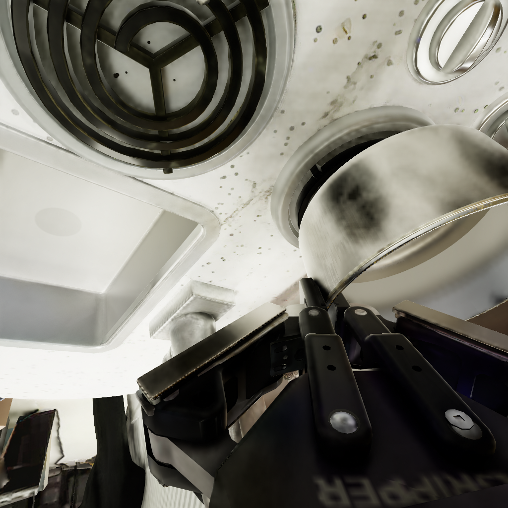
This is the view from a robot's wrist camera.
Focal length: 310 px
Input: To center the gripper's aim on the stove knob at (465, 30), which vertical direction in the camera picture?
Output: up
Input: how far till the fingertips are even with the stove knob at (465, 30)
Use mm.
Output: around 32 millimetres
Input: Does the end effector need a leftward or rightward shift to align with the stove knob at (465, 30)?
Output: right
